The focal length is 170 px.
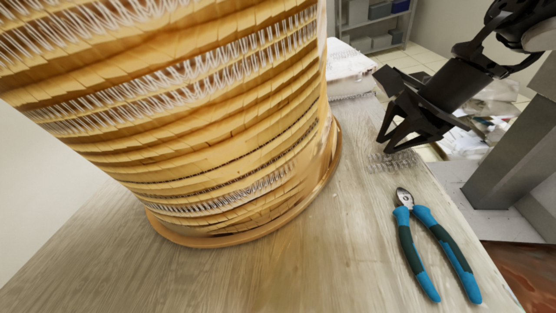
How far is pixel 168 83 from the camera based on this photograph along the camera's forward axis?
137mm

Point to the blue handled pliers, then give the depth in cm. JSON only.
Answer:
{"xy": [448, 248], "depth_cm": 20.5}

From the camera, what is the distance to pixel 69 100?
13.6cm

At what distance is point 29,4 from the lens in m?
0.097

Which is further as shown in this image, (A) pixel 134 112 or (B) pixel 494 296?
(B) pixel 494 296

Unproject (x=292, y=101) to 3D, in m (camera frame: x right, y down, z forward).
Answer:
(0.017, -0.066, 0.208)

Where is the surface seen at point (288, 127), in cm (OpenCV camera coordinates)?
(1.4, -3.8, 22.3)

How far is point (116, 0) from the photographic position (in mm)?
103

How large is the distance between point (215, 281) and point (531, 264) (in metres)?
0.524

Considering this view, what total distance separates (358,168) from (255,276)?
256 mm

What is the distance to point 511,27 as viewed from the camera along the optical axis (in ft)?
0.614

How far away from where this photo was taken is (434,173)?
3.214 ft

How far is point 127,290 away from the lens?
0.919 feet

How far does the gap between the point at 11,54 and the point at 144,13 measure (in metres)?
0.094

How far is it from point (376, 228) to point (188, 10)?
0.319 meters

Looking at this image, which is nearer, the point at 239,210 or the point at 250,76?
the point at 250,76

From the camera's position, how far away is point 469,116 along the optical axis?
127.6 centimetres

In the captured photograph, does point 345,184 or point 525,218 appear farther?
point 525,218
